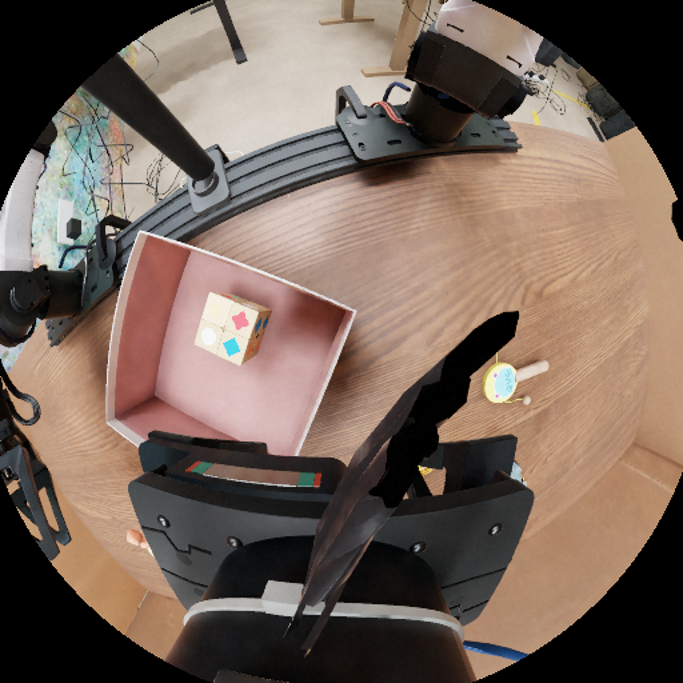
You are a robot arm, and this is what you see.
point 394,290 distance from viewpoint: 24.9 cm.
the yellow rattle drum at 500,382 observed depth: 25.6 cm.
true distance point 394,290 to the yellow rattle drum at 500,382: 17.0 cm.
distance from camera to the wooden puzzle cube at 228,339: 19.8 cm.
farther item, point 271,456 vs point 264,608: Point 271,456.
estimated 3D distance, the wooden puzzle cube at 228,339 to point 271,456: 15.7 cm.
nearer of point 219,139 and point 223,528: Point 223,528.
